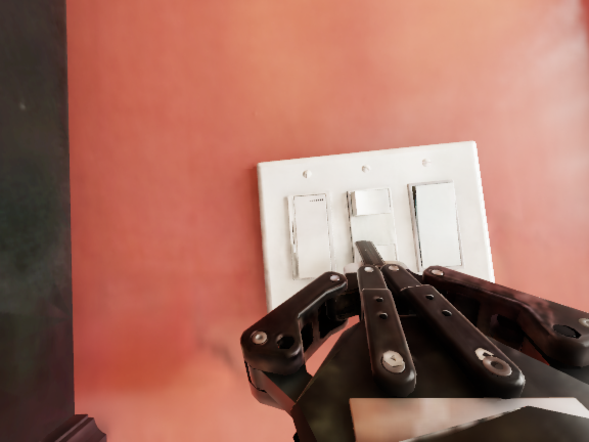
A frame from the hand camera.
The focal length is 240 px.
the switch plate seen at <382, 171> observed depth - 18.5cm
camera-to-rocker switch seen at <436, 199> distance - 17.5cm
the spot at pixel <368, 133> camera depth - 19.5cm
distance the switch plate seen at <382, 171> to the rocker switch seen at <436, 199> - 4.3cm
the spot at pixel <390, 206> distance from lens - 18.2cm
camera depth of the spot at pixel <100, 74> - 21.4cm
